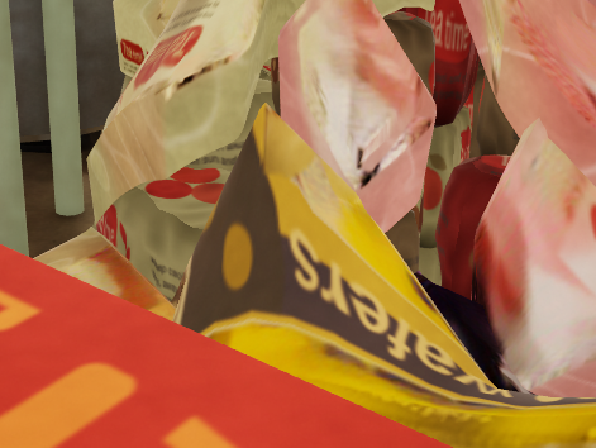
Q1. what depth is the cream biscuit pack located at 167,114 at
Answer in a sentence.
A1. That's 19.9 in.

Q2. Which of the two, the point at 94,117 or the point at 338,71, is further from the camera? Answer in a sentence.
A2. It would be the point at 94,117.

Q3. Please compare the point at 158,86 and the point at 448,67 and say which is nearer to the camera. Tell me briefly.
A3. The point at 158,86, by the look of it.

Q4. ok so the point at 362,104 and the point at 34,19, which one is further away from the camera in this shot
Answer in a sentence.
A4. The point at 34,19 sits farther back.

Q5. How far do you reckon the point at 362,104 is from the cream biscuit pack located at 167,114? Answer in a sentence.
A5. The distance is about 4.4 in.

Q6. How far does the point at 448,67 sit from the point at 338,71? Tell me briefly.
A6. Estimated: 4.7 in.

